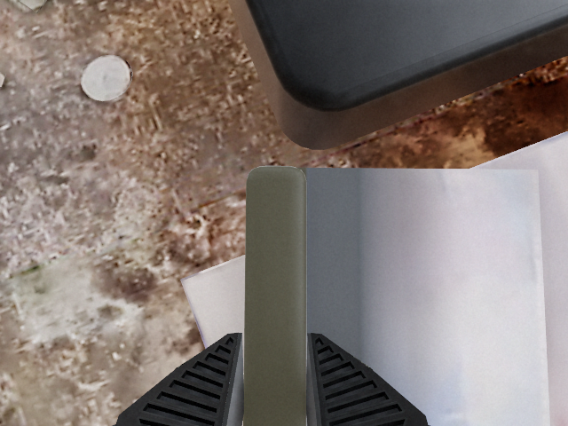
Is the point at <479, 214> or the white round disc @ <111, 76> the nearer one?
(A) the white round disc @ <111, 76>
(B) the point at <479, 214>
(B) the point at <479, 214>
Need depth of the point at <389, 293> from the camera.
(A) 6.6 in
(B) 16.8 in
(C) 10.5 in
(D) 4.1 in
(A) 6.6 in
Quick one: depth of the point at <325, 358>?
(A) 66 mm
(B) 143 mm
(B) 143 mm
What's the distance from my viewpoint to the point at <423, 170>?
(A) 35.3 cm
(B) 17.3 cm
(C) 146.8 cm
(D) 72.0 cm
(B) 17.3 cm
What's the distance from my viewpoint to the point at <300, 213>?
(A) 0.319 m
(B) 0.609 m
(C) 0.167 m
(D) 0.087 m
(C) 0.167 m
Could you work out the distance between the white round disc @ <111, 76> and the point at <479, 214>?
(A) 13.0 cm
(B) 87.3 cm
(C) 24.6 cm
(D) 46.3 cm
(B) 87.3 cm
